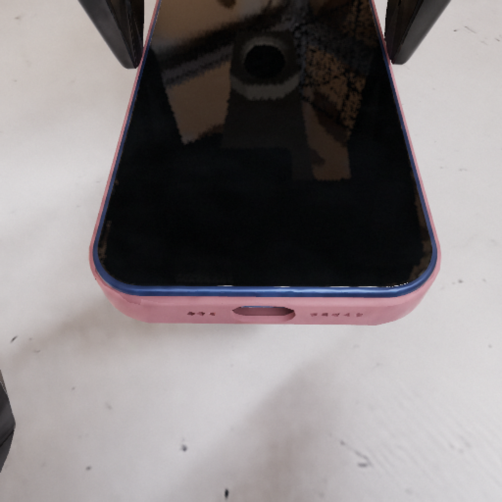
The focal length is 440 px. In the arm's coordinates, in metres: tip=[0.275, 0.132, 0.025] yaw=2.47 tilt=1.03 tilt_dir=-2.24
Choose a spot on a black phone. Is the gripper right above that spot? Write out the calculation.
Black phone: at (318, 150)
Going straight down, the gripper lands at: (260, 459)
Error right in the image ≈ 0.014 m
Error up in the image ≈ 0.057 m
Image right, in the arm's axes = (cos(yaw), sin(yaw)) = (cos(2.47), sin(2.47)) = (-0.783, 0.622)
Image up, in the arm's axes = (-sin(yaw), cos(yaw)) = (-0.622, -0.783)
Move = error right × image right + error up × image up = 0.014 × (-0.783, 0.622) + 0.057 × (-0.622, -0.783) = (-0.046, -0.036) m
Target = tip + move = (0.275, 0.132) + (-0.046, -0.036) = (0.229, 0.096) m
Distance to move = √((-0.046)² + (-0.036)²) = 0.058 m
Lined up (within 0.02 m)? 0.058 ≥ 0.02, so no
